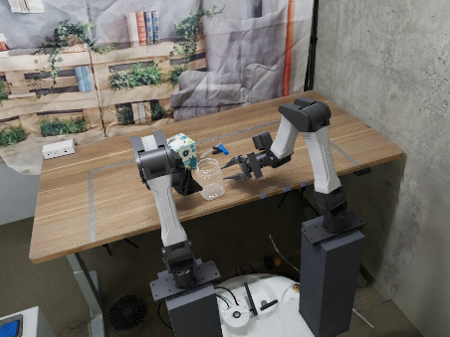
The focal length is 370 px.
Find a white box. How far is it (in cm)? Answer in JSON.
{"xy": [59, 147], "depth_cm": 176.3}
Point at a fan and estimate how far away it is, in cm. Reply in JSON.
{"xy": [131, 318], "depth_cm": 195.2}
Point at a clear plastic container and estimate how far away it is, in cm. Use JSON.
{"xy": [209, 178], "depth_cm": 133.9}
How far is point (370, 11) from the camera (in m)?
1.505
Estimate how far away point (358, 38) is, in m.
1.620
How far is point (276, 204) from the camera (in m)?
2.626
